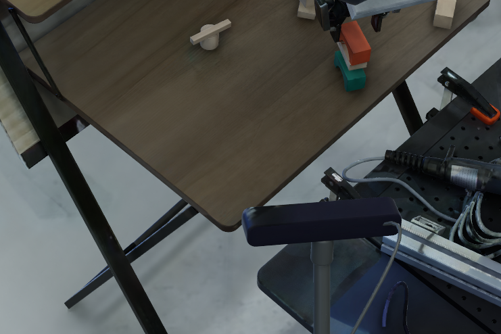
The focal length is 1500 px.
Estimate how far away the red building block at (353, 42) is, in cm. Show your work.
Actual size ≈ 6.7 cm
Endpoints: (344, 23), (363, 62)
Size in pixels = √((363 − 344)² + (62 − 23)²) = 43 px
Depth = focal length × actual size ÷ size in pixels = 1500 × 6.7 ÷ 43 = 233.7 cm
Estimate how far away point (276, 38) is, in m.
2.366
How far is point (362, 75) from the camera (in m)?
2.283
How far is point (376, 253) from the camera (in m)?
2.080
